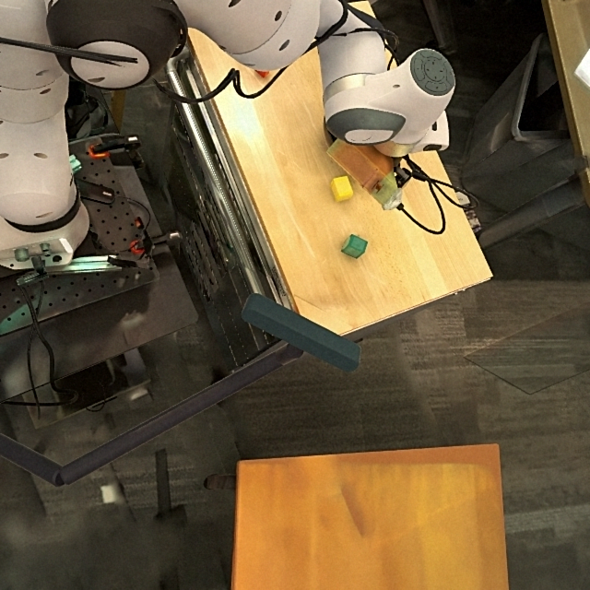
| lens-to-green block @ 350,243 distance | 1113 mm |
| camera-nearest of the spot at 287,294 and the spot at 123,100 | the spot at 287,294 |
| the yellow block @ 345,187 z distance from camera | 1150 mm |
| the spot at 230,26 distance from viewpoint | 559 mm |
